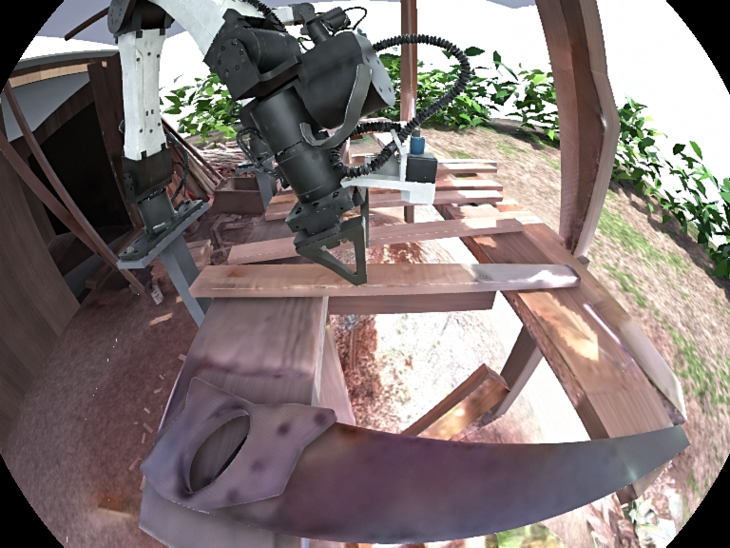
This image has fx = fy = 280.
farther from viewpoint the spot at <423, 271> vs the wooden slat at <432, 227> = wooden slat at <432, 227>
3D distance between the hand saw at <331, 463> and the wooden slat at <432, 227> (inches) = 14
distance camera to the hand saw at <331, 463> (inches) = 7
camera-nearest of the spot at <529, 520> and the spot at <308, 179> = spot at <529, 520>
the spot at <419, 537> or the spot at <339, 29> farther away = spot at <339, 29>
